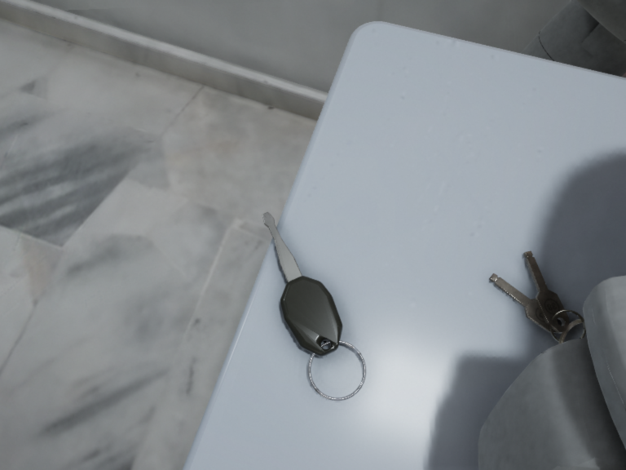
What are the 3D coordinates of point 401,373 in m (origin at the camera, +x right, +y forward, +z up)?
(0.048, 0.275, -0.075)

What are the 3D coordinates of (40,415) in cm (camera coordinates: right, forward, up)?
(-52.7, 96.4, -34.9)

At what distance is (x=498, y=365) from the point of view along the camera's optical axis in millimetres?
277

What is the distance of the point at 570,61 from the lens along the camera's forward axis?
59.1 centimetres

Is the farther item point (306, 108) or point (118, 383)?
point (306, 108)

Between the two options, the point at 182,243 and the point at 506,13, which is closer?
the point at 506,13

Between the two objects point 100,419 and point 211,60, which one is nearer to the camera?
point 100,419

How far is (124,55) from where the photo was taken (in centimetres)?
127.0

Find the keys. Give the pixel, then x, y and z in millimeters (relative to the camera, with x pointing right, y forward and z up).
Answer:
[553, 308], at (134, 284, -41)

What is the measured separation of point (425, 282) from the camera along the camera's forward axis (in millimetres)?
294

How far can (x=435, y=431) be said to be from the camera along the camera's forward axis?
0.868 ft

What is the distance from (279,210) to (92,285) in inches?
16.94

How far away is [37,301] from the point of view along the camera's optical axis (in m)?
1.047

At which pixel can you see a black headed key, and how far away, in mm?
(301, 314), 277 mm

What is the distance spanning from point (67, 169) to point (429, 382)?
1118mm

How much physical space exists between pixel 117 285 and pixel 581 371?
1.022 m

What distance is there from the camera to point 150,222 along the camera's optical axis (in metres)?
1.115

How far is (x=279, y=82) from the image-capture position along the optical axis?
1159mm

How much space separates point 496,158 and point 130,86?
113.7cm
